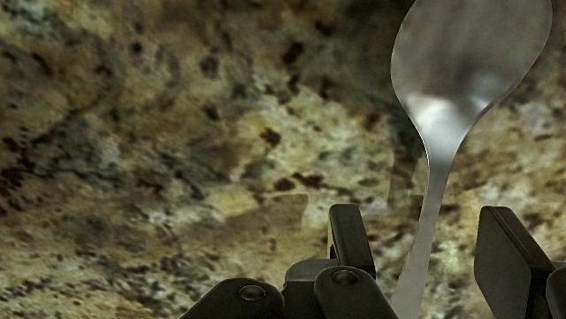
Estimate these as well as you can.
Camera-to-metal spoon near (433, 88) range? Tell me briefly. Maybe 16.1 centimetres.
Estimate depth: the surface at (107, 56). Tell me briefly. 15.9 centimetres or so.
How far does the surface at (455, 245) lie from the point of view of this shot? Tell me briefly. It's about 20.2 centimetres away.
Give the depth of the surface at (375, 240) relative to the camera. Tell me briefly. It's 20.1 centimetres away.
